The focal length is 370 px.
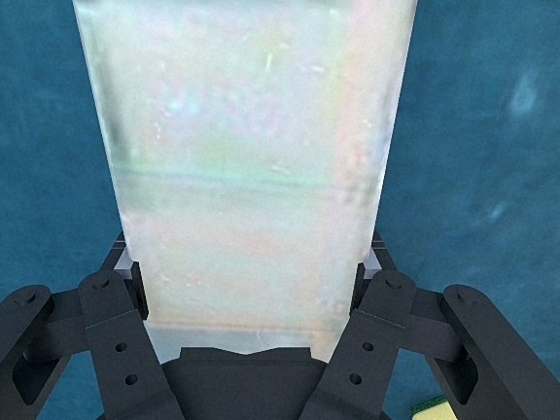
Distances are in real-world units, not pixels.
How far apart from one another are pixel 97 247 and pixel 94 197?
38mm

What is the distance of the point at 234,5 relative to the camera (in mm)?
79

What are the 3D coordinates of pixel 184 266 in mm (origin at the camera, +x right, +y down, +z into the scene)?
(-30, 18, 113)

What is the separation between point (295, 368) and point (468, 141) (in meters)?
0.174

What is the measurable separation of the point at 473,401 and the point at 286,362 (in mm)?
47

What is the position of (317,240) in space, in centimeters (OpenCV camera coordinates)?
(1.1, 0.9, 11.1)

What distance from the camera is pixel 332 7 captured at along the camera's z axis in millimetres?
80

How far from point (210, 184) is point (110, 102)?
1.26 inches

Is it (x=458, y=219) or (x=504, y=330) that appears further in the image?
(x=458, y=219)

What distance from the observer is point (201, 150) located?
9.5cm

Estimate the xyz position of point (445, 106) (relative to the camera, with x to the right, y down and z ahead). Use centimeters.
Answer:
(8.5, -5.4, 19.6)

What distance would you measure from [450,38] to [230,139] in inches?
5.57

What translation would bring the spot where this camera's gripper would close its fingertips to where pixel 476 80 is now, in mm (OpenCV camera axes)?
(110, -73, 41)

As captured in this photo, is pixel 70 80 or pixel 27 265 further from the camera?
pixel 27 265

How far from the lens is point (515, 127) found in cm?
20.3

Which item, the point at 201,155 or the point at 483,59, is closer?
the point at 201,155

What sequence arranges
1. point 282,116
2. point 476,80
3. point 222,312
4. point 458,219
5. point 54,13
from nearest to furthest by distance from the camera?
point 282,116, point 222,312, point 54,13, point 476,80, point 458,219

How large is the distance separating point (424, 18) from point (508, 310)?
0.209m

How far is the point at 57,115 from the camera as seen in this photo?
7.49 inches

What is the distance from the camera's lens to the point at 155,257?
0.111 m

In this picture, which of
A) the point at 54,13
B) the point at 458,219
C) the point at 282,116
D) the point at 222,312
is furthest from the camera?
the point at 458,219

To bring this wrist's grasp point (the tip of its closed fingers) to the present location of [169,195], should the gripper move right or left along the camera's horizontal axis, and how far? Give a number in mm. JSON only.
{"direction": "left", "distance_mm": 18}

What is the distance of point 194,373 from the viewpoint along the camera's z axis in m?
0.080

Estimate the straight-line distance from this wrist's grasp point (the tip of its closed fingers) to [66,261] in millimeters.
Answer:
163

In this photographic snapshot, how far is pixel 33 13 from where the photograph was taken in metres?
0.166

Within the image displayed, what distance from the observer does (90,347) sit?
0.077 m

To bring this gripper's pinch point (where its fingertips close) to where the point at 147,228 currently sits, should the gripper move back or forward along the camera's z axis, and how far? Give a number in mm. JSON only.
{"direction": "back", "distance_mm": 43}
